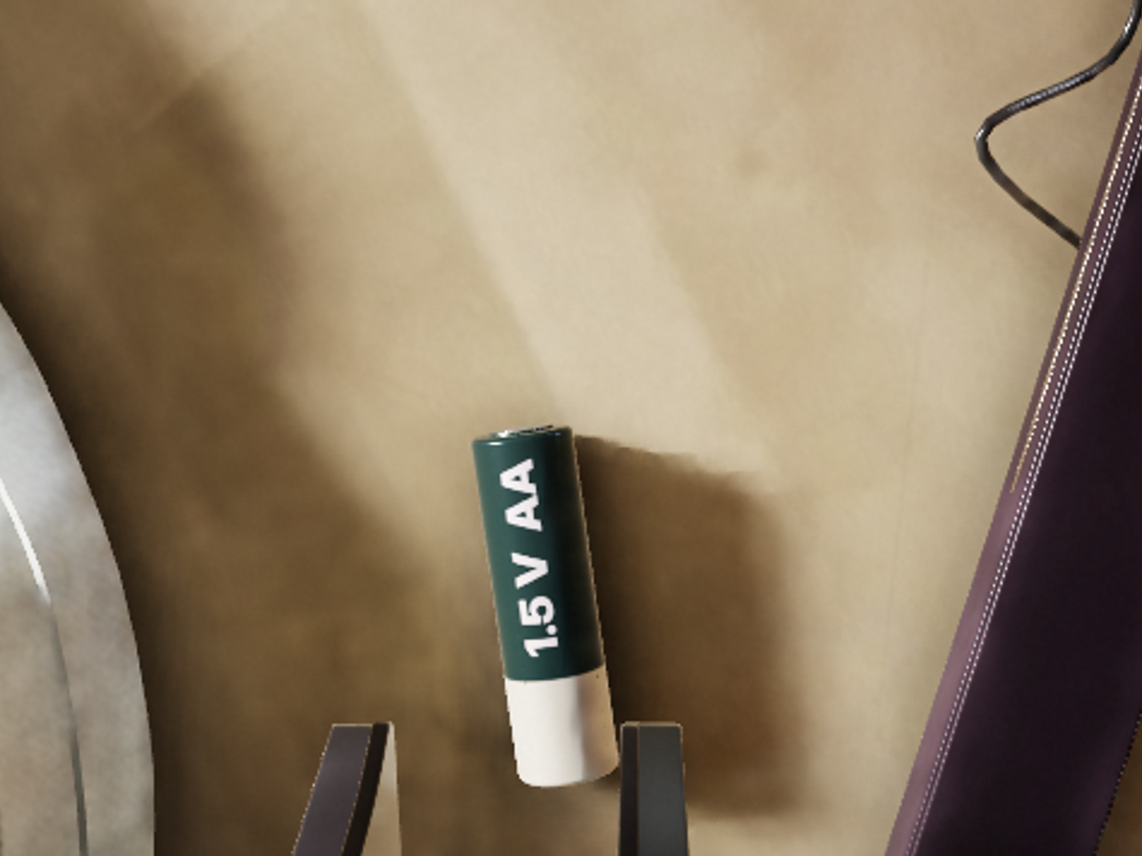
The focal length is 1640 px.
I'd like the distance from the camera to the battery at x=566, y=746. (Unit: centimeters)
22.3 centimetres
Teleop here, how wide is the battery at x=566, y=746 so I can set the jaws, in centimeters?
1.4 centimetres
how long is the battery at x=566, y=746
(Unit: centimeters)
5.0 centimetres
